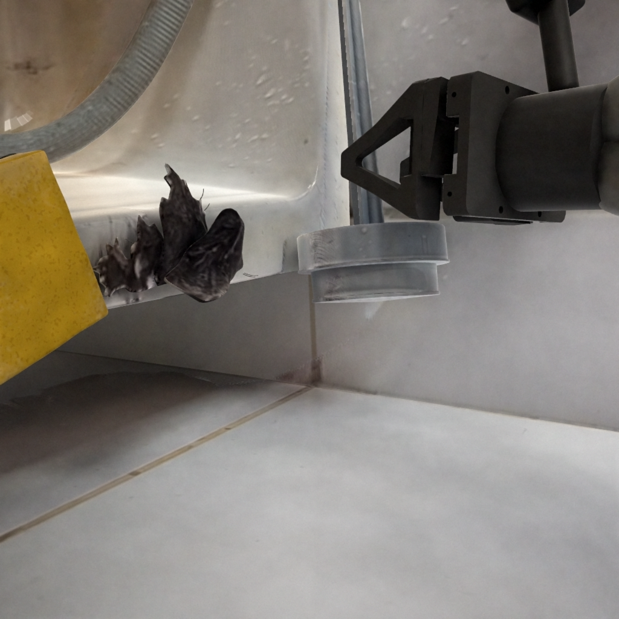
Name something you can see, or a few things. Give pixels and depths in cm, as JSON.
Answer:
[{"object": "grey ribbed drain hose", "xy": [48, 138], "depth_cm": 43.7}]

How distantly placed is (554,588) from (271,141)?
33.4 cm

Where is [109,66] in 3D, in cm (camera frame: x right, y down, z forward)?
(-16.6, -20.2, 51.6)

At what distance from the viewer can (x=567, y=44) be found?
29.3cm

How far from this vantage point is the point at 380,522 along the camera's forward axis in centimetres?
29.2

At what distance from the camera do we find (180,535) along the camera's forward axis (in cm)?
28.7

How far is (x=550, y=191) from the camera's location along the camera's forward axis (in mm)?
287

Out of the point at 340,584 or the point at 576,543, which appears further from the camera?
the point at 576,543

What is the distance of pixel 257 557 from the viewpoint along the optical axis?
268mm

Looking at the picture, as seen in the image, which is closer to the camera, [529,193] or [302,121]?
[529,193]

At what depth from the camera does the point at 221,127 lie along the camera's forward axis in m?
0.472

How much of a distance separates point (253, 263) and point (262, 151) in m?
0.116

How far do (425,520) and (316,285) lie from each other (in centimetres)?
15.4

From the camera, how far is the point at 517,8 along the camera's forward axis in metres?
0.293

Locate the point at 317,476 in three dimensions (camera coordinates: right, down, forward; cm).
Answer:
(0.4, 9.2, 34.5)

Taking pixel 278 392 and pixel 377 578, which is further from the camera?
pixel 278 392

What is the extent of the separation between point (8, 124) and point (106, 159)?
0.100m

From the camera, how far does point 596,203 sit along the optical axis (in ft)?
0.923
